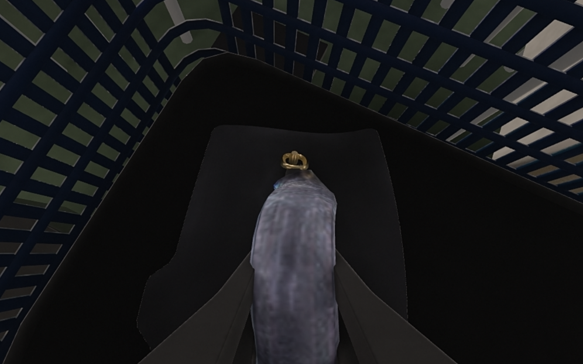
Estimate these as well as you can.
Input: From the blue crate at 8,93, how far is the spot at pixel 301,289 (centimetres)? Roughly is fine.
Output: 20 cm
Input: closer one? the blue crate at 8,93 / the spot at pixel 520,340
Output: The blue crate at 8,93
Input: i need the depth for the spot at pixel 220,175
Measure in centimetres. Roughly is fine.
Output: 17 cm
